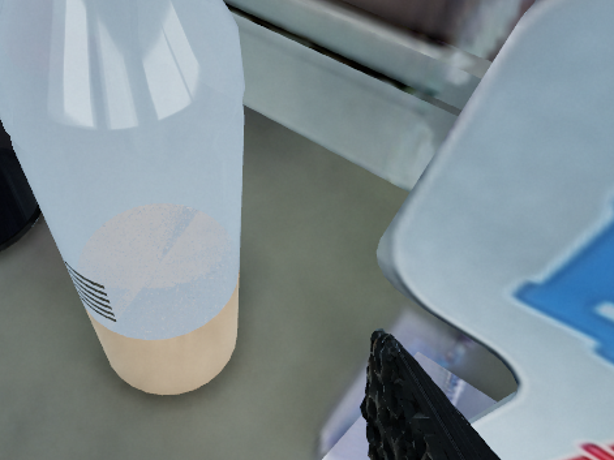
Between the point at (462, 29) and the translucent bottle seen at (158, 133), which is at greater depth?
The point at (462, 29)
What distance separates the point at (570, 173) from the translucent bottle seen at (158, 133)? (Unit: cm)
Approximately 8.8 centimetres
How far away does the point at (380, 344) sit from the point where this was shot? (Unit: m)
Approximately 0.099 metres
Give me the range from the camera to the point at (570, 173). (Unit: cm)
Approximately 12.5 centimetres
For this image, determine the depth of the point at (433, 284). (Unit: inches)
Approximately 6.8 inches
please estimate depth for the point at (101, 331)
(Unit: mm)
Approximately 198 millimetres
